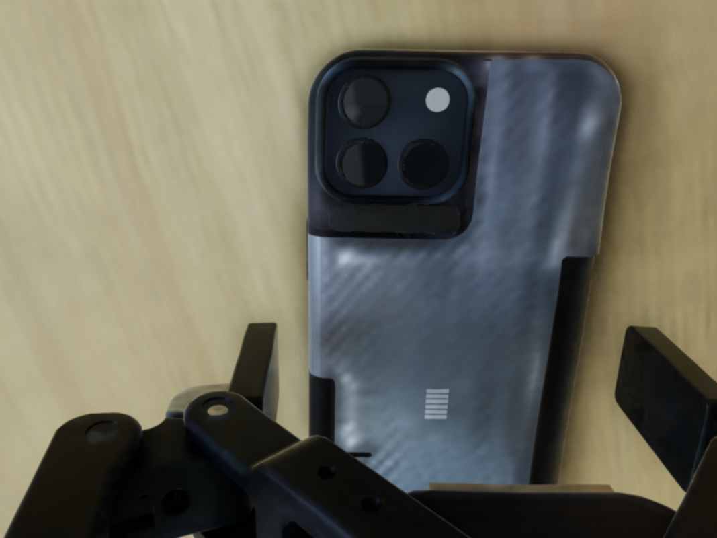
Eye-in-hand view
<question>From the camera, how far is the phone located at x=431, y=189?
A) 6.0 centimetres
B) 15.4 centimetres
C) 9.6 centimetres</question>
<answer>B</answer>
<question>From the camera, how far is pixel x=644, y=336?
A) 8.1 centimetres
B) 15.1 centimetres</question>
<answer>B</answer>
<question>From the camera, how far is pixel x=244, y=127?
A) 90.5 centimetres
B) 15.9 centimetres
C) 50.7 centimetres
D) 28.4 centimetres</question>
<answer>B</answer>
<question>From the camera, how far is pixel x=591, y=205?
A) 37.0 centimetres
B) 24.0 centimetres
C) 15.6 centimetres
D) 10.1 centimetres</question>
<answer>C</answer>
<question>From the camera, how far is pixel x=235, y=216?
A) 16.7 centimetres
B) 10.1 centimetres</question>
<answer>A</answer>
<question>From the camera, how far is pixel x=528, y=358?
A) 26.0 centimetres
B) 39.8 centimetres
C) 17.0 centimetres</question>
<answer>C</answer>
